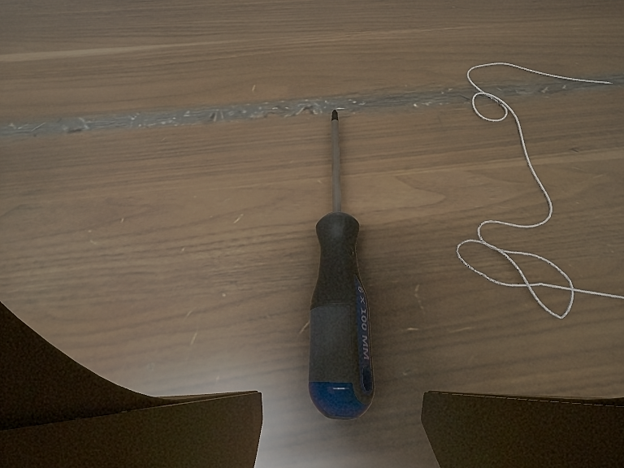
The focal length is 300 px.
The white string located at column 497, row 222 has a depth from the camera of 21 centimetres.
The point at column 284, row 243 has a depth from the camera of 20 centimetres.
The point at column 404, row 411 has a depth from the camera of 16 centimetres.
The point at column 17, row 347 has a depth from the camera of 2 centimetres.
The point at column 267, row 137 has a depth from the camera of 24 centimetres.
The point at column 332, row 357 has a depth from the camera of 14 centimetres.
The distance between the lens and the point at column 23, row 54 is 29 centimetres.
In camera coordinates, the point at column 88, row 119 has a depth of 25 centimetres.
